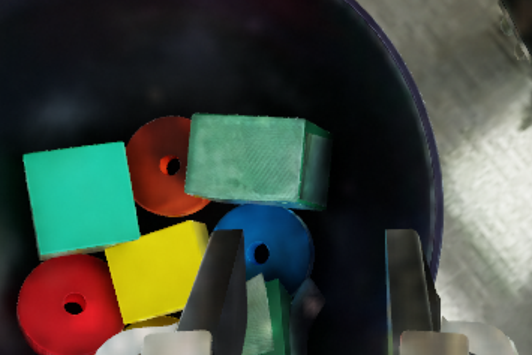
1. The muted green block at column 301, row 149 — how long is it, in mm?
48 millimeters
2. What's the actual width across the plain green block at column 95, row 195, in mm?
32 millimeters
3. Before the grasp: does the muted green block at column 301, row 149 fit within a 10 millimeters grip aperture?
No
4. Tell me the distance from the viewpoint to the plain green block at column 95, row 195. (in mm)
311 millimeters
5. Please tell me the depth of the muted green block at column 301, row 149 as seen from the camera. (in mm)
291 millimeters
